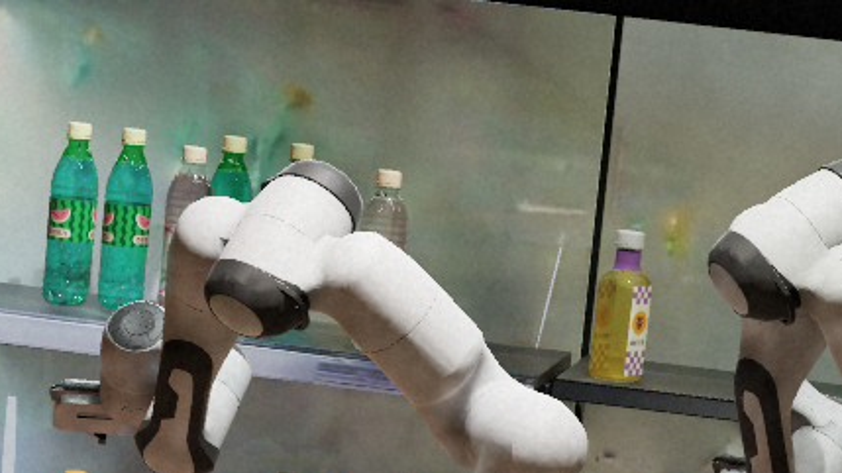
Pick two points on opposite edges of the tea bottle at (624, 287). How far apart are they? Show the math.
Real size ≈ 19.1 cm
Edge pixels: (614, 382), (631, 231)
Size in the image = √((631 - 614)² + (382 - 231)²) = 152 px
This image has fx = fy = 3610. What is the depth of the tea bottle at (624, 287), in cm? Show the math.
Distance from the camera = focal length · real size / size in the image = 3610 · 19.1 / 152 = 453.6 cm
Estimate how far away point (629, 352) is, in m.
4.557
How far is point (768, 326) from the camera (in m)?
4.044
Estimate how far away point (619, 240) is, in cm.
455.4
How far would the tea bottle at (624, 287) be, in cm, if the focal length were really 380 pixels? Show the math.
Distance from the camera = focal length · real size / size in the image = 380 · 19.1 / 152 = 47.8 cm
